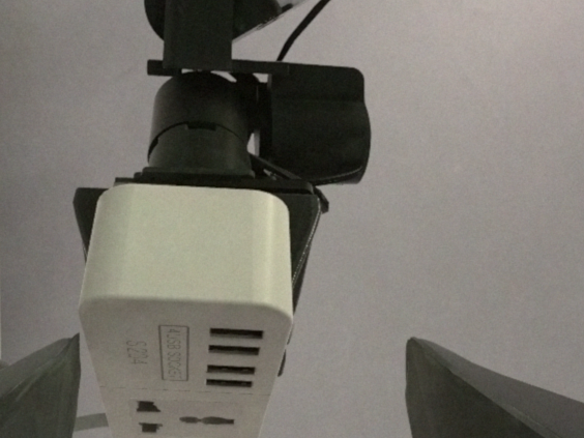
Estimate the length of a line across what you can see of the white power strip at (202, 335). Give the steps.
Physical size ≈ 4.8 cm
Opposite edges: (82, 330), (287, 340)
Size in the image = √((287 − 82)² + (340 − 330)²) = 205 px
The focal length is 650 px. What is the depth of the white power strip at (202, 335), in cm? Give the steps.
Distance from the camera = focal length × physical size ÷ size in the image = 650 × 4.8 ÷ 205 = 15.2 cm
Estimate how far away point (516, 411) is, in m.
0.097
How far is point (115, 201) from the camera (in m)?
0.156
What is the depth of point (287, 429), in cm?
64.2
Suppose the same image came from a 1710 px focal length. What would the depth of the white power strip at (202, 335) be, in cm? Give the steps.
Distance from the camera = focal length × physical size ÷ size in the image = 1710 × 4.8 ÷ 205 = 40.0 cm
